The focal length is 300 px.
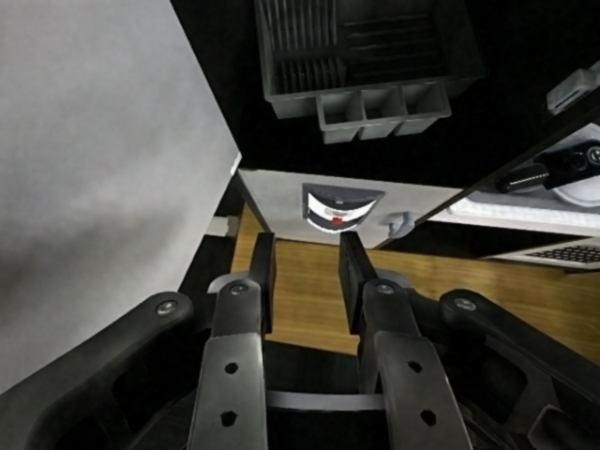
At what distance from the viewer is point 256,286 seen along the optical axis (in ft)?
0.277

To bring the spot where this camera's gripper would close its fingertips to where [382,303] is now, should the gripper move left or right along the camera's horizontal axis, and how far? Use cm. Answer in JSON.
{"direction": "right", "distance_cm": 1.7}

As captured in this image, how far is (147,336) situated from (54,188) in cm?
11.4

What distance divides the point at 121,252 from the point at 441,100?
32.0 centimetres

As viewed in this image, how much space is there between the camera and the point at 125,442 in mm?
68

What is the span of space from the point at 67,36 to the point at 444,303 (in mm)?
166

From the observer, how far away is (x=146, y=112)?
0.581 ft

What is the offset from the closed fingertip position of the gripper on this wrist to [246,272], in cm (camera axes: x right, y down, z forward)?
(-2.2, 0.5, -2.7)

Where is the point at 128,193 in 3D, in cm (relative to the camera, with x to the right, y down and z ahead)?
(-10.7, -2.0, 18.8)

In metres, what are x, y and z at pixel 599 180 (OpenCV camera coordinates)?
(0.401, -0.060, 0.402)

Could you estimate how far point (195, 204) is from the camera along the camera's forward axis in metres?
0.282

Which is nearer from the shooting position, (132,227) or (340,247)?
(340,247)

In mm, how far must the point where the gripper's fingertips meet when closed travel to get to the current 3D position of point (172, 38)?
150

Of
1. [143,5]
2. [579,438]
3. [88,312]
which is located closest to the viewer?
[579,438]

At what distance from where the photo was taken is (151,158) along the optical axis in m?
0.197

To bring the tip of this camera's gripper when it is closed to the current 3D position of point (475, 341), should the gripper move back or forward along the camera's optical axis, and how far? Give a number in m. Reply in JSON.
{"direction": "back", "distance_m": 0.054}

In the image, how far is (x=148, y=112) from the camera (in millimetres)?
179

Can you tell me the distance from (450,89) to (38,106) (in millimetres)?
365

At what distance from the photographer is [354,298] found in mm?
95

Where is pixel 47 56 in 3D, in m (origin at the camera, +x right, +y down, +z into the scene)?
(-0.097, -0.065, 0.115)

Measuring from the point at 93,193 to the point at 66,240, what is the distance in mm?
27

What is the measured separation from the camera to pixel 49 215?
0.463ft

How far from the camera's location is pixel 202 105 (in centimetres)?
23.2

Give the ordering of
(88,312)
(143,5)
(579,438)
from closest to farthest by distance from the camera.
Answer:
(579,438) < (143,5) < (88,312)

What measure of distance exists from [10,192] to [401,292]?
0.153 meters

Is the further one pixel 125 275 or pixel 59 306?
pixel 125 275
